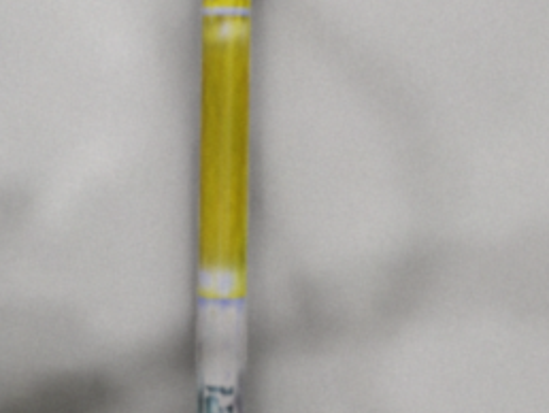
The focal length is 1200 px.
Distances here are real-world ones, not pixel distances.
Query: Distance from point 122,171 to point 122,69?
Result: 1.6 centimeters
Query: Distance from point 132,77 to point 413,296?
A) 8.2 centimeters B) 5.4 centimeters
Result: B)
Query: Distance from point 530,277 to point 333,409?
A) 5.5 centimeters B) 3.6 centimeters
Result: B)
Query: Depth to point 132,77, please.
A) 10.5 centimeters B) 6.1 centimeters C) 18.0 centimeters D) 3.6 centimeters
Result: C)
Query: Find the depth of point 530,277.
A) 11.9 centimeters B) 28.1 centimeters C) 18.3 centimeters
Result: C)
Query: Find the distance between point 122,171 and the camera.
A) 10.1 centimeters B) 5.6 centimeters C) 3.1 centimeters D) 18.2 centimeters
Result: D)
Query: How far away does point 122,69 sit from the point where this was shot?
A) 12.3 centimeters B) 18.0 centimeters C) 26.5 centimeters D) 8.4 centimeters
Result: B)
